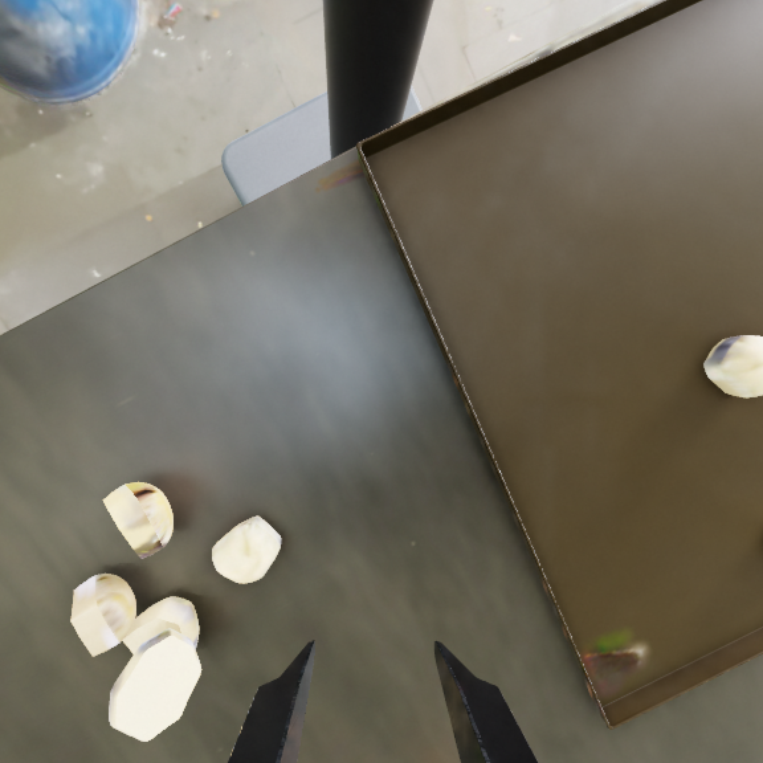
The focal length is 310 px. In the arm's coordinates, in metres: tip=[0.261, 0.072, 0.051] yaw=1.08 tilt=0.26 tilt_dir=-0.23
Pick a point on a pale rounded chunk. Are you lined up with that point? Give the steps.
Pale rounded chunk: pixel (235, 555)
Spot straight below the gripper: (361, 527)
Gap right in the image ~ -0.080 m
Gap up in the image ~ -0.001 m
Image right, in the arm's axes = (cos(yaw), sin(yaw)) = (cos(1.08), sin(1.08)) = (0.471, 0.882)
Image up, in the arm's axes = (-sin(yaw), cos(yaw)) = (-0.882, 0.471)
Move = gap right * image right + gap up * image up = -0.080 * (0.471, 0.882) + (-0.001) * (-0.882, 0.471) = (-0.037, -0.071) m
Goal = tip + move = (0.261, 0.072) + (-0.037, -0.071) = (0.224, 0.001) m
Length of the move = sqrt((-0.037)**2 + (-0.071)**2) = 0.080 m
Lined up (within 0.02 m)? 0.080 >= 0.02, so no
